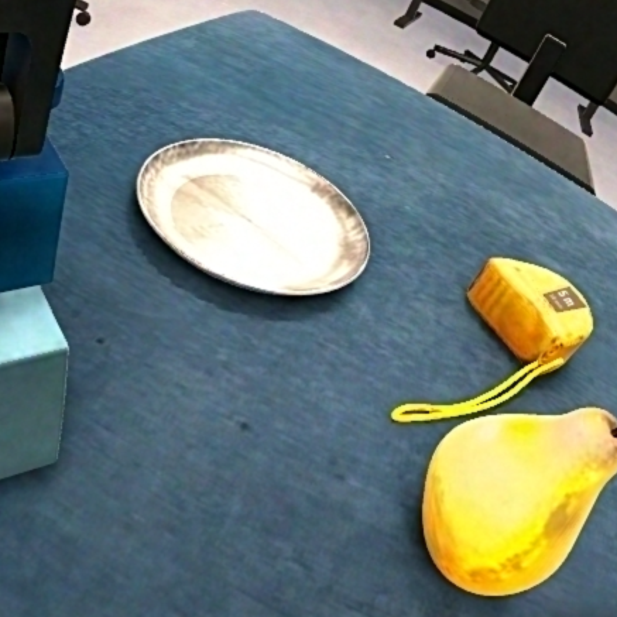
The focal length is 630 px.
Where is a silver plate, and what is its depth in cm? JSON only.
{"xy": [263, 213], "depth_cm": 36.8}
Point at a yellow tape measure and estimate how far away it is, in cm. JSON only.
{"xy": [556, 326], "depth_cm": 34.2}
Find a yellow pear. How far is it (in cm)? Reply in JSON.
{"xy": [549, 476], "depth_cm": 19.6}
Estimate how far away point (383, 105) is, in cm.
57.2
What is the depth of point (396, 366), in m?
0.318
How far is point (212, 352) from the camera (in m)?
0.281
